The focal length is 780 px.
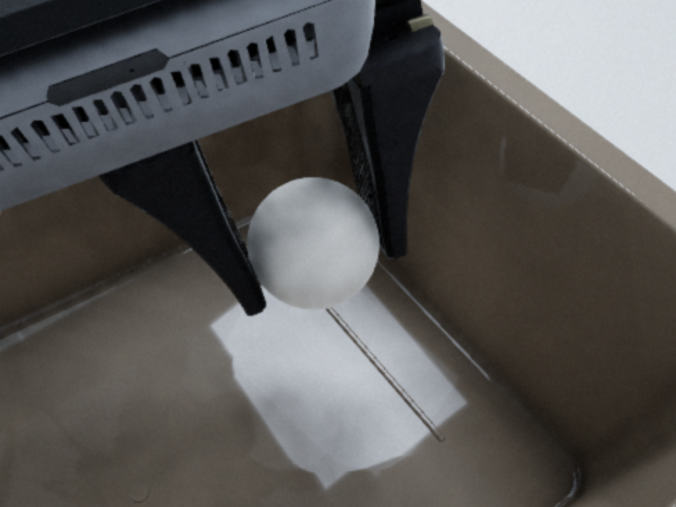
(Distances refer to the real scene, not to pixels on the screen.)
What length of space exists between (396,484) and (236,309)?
0.281ft

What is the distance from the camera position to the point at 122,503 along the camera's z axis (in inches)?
9.40

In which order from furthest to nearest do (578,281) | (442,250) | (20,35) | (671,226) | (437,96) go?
(442,250), (437,96), (578,281), (671,226), (20,35)

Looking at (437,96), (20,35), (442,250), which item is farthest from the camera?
(442,250)

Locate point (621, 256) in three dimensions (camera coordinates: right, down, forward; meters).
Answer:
(0.083, 0.001, 0.229)

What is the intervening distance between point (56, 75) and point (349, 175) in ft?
0.69

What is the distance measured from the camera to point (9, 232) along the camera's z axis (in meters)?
0.26

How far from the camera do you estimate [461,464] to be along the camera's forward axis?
0.26 metres

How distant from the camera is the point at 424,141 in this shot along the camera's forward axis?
277mm

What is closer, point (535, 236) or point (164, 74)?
point (164, 74)

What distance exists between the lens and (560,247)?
0.802 feet

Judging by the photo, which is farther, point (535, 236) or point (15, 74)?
point (535, 236)

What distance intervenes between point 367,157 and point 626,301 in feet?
0.29

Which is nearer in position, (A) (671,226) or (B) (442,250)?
(A) (671,226)

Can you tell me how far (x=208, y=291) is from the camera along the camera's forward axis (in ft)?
0.96

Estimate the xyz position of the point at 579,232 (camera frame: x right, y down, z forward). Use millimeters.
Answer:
(73, -7, 237)

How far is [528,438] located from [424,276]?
0.227ft

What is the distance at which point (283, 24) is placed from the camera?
0.372ft

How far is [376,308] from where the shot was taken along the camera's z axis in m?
0.30

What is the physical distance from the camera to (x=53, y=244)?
0.27 meters

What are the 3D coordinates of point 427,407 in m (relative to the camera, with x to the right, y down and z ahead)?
(0.031, 0.053, 0.272)

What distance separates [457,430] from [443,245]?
65mm

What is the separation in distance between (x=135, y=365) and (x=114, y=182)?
104mm
